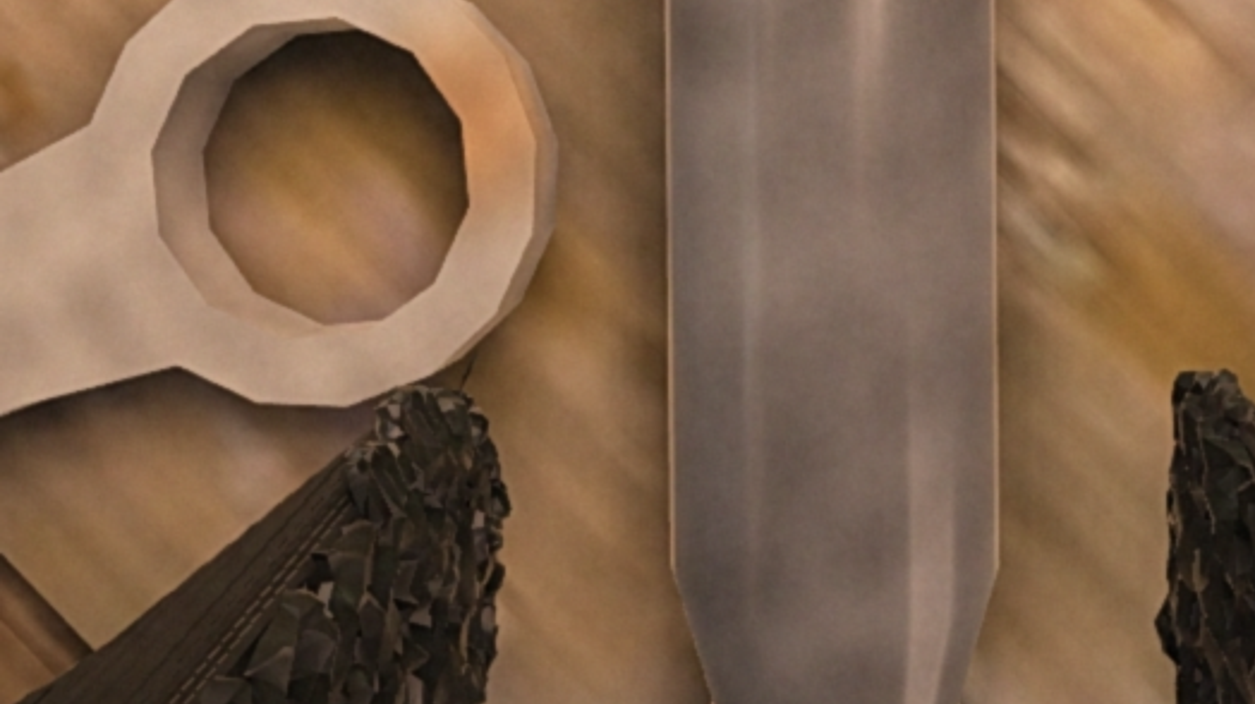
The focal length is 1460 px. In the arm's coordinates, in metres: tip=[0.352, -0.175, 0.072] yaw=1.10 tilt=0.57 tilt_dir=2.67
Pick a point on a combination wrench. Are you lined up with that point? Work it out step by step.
Combination wrench: pixel (113, 192)
Going straight down, the gripper lands at: (822, 408)
Gap right in the image ≈ -0.054 m
Gap up in the image ≈ 0.018 m
Image right, in the arm's axes = (cos(yaw), sin(yaw)) = (cos(1.10), sin(1.10)) = (0.454, 0.891)
Image up, in the arm's axes = (-sin(yaw), cos(yaw)) = (-0.891, 0.454)
Move = gap right × image right + gap up × image up = -0.054 × (0.454, 0.891) + 0.018 × (-0.891, 0.454) = (-0.041, -0.040) m
Target = tip + move = (0.352, -0.175) + (-0.041, -0.040) = (0.311, -0.215) m
Distance to move = √((-0.041)² + (-0.040)²) = 0.057 m
Lined up (within 0.02 m)? 0.057 ≥ 0.02, so no
